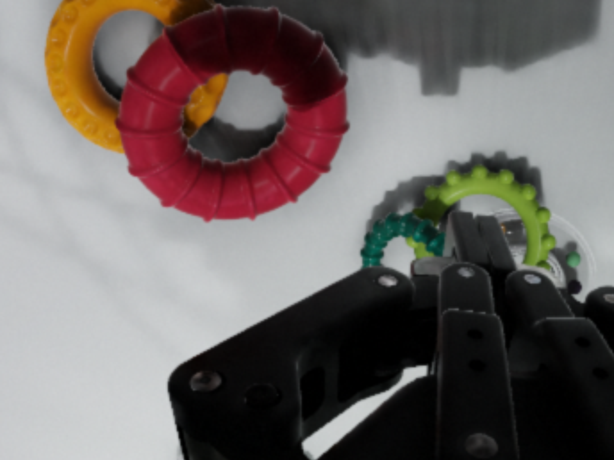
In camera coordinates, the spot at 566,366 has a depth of 0.089 m.
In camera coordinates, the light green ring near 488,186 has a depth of 0.241 m.
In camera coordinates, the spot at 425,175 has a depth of 0.258 m.
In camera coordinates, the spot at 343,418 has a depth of 0.334 m.
